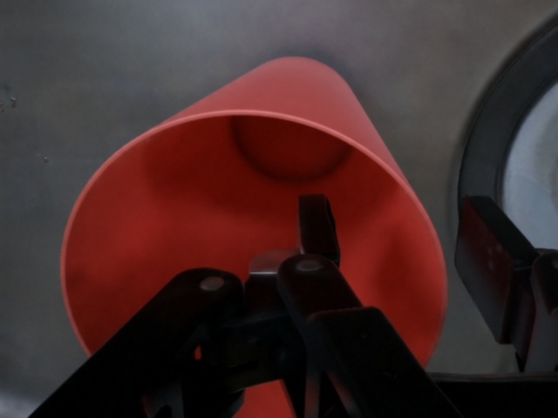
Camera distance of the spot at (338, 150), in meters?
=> About 0.287 m.
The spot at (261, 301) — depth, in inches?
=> About 4.8 in.
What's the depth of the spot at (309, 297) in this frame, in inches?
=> About 4.4 in.
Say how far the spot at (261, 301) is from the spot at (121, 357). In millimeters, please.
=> About 32 mm.
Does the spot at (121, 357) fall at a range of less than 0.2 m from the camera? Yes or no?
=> Yes.
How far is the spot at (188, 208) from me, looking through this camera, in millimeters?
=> About 227 mm.
